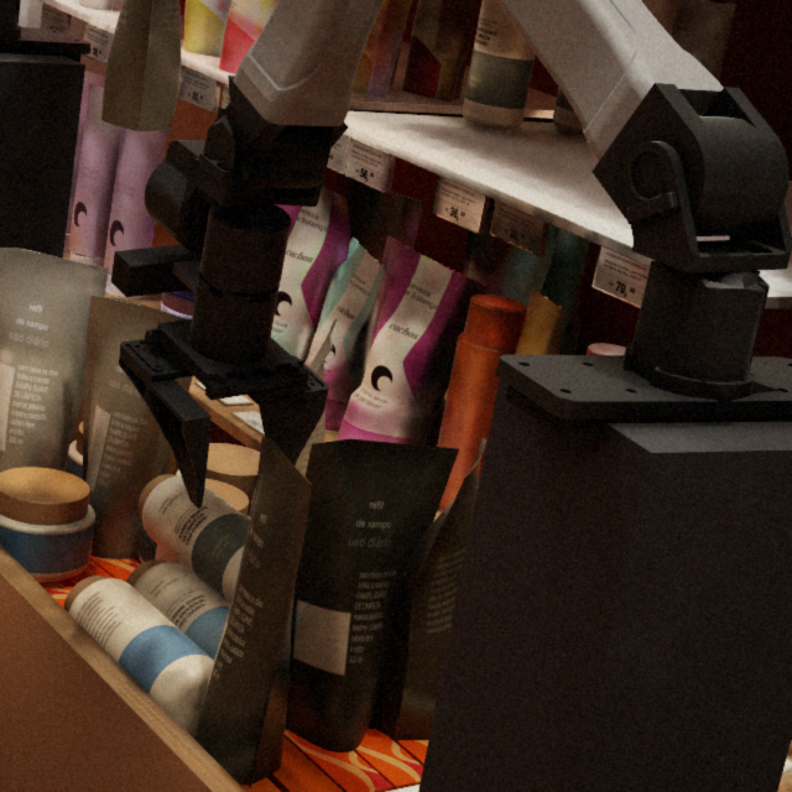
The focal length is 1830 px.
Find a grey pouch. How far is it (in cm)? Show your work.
Position in the image: (142, 66)
Opposite edges: (106, 61), (180, 68)
Apparent size = √((180 − 106)² + (68 − 61)²) = 74 px
Physical size ≈ 5.9 cm
Distance from the camera = focal length × physical size ÷ apparent size = 1830 × 5.9 ÷ 74 = 145.9 cm
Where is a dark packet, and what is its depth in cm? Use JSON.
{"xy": [256, 723], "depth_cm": 118.5}
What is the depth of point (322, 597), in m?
1.248
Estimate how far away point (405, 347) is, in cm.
158.5
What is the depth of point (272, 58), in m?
1.186
